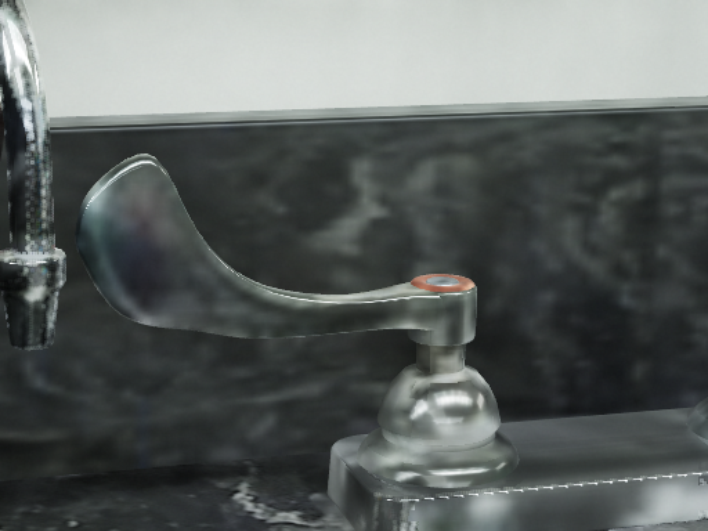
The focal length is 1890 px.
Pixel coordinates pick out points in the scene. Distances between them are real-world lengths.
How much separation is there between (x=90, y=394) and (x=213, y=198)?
68 millimetres

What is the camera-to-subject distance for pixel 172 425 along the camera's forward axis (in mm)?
567

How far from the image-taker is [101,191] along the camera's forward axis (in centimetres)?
46.6

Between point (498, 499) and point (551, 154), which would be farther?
point (551, 154)

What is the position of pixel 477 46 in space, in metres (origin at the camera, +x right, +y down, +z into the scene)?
(0.038, -0.068, 0.588)

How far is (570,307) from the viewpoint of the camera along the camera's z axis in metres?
0.597

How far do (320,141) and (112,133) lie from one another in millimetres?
62

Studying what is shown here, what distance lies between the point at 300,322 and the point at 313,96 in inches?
3.99

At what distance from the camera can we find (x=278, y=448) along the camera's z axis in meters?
0.579

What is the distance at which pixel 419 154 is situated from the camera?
57.0 centimetres

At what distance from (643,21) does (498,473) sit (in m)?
0.167

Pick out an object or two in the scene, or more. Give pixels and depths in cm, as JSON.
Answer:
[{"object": "hot water lever", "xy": [120, 252], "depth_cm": 47.1}]

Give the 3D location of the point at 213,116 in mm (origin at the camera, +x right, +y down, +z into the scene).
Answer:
(-41, -44, 559)

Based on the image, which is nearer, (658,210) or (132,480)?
(132,480)

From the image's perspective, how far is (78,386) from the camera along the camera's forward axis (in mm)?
556

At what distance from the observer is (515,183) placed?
22.90 inches

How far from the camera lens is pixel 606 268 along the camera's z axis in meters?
0.598
